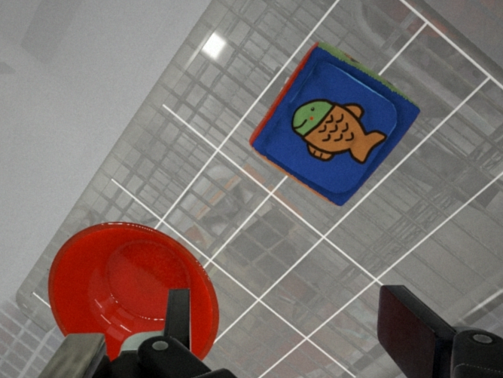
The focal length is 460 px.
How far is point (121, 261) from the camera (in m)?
0.45
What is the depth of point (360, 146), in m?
0.28
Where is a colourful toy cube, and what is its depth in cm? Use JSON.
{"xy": [330, 125], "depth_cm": 28.5}
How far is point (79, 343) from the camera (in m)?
0.11
